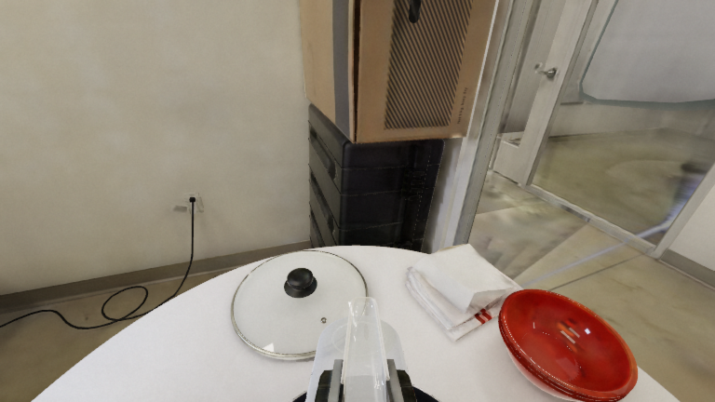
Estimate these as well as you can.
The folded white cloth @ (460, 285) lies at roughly 20 inches from the camera.
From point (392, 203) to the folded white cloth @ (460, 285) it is 19 inches.
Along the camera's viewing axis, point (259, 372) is 16 inches out.
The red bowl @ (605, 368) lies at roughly 15 inches from the camera.
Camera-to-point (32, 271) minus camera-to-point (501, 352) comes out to 33 inches.
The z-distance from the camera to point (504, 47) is 29 inches.
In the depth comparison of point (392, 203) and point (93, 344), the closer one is point (392, 203).
